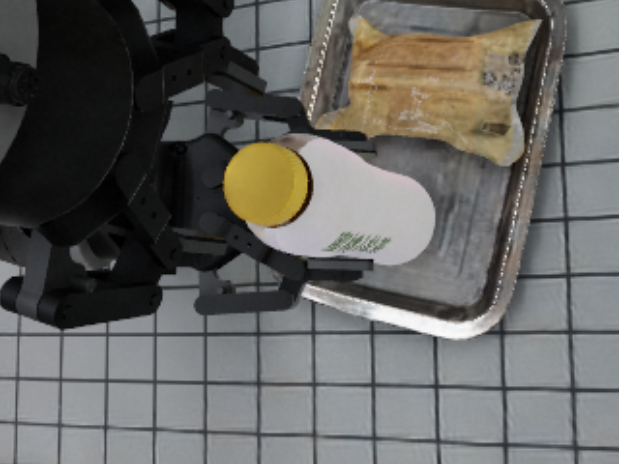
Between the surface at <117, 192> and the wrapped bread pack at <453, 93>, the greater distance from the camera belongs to the wrapped bread pack at <453, 93>.
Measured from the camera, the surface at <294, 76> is 0.654 m away.
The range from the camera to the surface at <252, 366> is 0.649 m.
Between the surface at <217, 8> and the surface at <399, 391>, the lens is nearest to the surface at <217, 8>.
